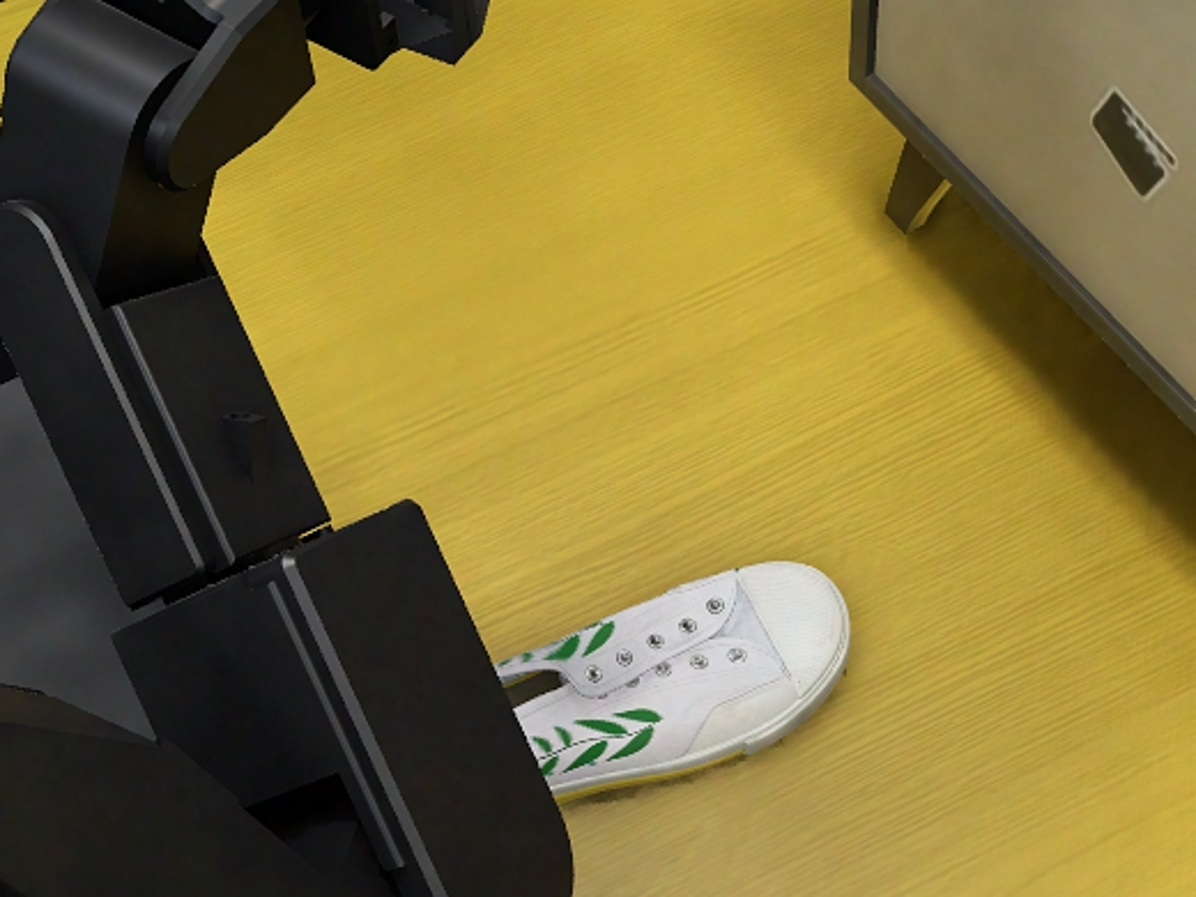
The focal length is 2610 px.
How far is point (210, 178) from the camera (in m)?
0.947
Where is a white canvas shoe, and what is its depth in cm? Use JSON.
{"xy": [679, 691], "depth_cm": 130.6}
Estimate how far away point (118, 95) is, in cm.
89.5
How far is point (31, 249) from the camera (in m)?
0.916
